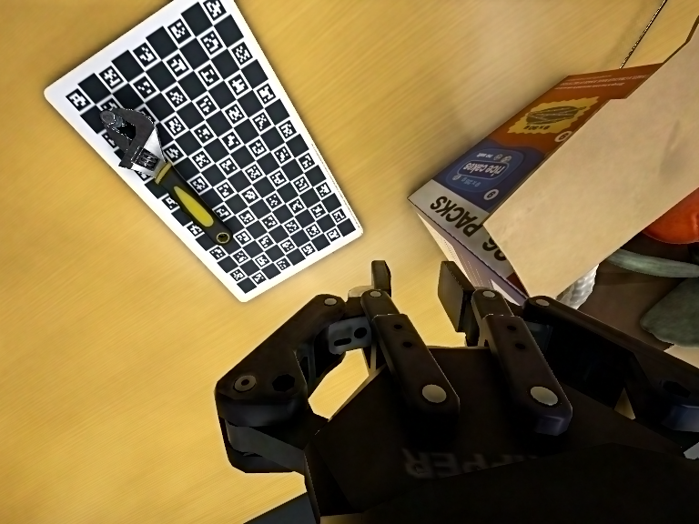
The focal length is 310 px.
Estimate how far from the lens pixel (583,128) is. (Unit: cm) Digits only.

16.2

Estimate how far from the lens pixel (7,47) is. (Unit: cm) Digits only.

28.6

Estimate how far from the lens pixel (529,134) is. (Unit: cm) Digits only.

33.3

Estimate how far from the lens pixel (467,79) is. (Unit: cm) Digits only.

35.4

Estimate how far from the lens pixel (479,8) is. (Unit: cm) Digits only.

32.2

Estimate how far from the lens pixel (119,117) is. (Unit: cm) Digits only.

29.8

